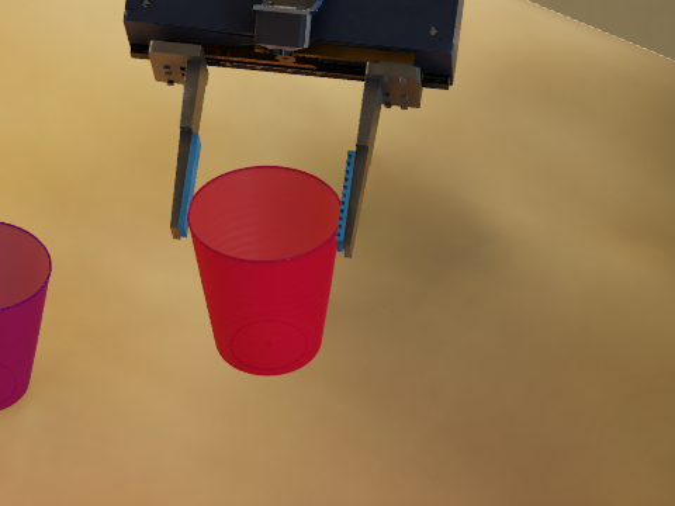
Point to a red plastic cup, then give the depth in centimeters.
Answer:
[269, 325], 161.9 centimeters

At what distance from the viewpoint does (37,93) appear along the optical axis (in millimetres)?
2007

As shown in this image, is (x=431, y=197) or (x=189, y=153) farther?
(x=431, y=197)

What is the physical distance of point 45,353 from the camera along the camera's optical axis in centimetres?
182.9

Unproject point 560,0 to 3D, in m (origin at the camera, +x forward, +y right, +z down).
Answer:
(3.386, 0.223, -0.252)

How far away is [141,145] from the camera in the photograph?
197.5 cm

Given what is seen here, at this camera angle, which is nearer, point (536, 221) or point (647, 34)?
point (536, 221)

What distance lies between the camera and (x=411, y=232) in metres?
1.928

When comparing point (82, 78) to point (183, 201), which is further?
point (82, 78)

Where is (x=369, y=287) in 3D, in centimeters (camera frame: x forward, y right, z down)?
(188.8, 1.8, 1.9)

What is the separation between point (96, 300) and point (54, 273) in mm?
32

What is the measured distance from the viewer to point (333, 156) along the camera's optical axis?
6.488ft

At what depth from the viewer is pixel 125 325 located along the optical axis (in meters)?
1.851

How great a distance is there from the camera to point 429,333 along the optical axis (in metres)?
1.861

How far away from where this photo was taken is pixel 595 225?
194.3 cm

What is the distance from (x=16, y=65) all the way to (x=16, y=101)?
0.036 meters

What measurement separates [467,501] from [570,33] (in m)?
0.428

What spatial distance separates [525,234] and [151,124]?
0.233m
